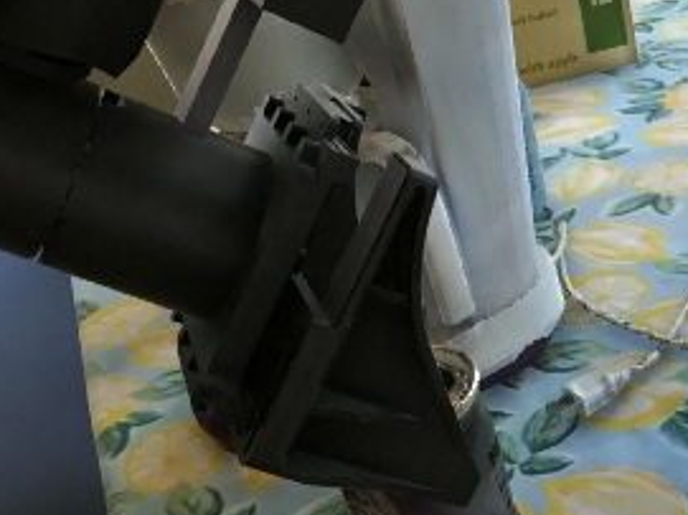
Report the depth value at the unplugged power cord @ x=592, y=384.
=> 787 millimeters.
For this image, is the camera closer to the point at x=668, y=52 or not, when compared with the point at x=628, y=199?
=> nope
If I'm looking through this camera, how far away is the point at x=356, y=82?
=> Roughly 783 millimeters from the viewpoint.
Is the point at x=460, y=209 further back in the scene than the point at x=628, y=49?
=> nope
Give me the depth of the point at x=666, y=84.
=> It's about 1236 millimeters away.
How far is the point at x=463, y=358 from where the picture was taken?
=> Roughly 451 millimeters from the viewpoint.
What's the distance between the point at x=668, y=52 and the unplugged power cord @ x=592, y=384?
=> They're about 627 millimeters apart.
